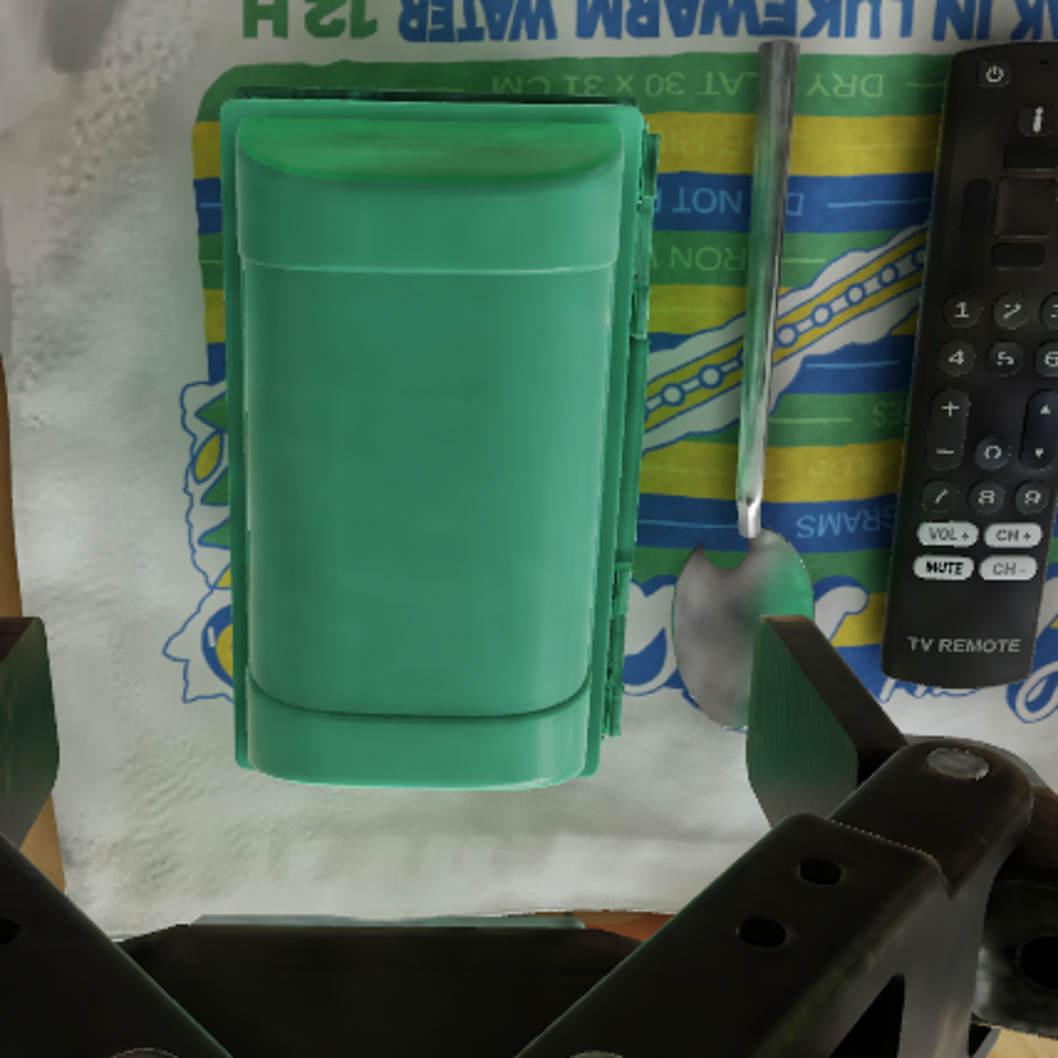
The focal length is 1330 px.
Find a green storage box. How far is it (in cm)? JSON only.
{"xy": [449, 489], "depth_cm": 23.2}
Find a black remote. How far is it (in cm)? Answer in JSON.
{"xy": [999, 132], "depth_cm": 29.5}
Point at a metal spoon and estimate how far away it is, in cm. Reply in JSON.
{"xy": [704, 652], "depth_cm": 33.5}
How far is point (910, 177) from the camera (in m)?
0.31
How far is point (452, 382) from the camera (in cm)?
22.6
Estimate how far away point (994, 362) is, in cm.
30.9
